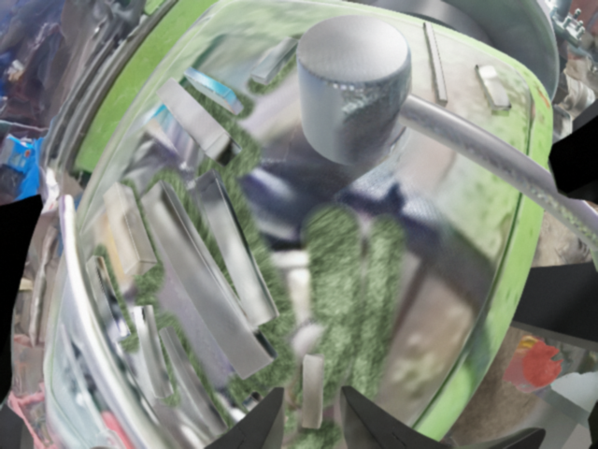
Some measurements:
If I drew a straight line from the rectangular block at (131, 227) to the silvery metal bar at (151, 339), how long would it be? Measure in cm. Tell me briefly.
6.5 centimetres
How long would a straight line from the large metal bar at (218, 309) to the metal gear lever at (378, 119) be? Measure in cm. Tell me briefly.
About 10.7 centimetres.
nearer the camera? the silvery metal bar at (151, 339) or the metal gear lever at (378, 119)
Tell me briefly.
The closer one is the metal gear lever.
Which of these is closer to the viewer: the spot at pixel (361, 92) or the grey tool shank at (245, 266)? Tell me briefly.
The nearer one is the spot at pixel (361, 92).
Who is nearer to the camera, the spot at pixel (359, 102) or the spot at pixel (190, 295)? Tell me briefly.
The spot at pixel (359, 102) is closer to the camera.
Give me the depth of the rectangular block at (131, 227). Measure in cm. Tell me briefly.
It's roughly 13.0 centimetres from the lens.
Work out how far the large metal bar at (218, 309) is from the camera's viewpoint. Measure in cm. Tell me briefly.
Roughly 11.3 centimetres.
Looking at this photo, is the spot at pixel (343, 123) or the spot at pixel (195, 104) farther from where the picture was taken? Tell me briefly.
The more distant is the spot at pixel (195, 104).
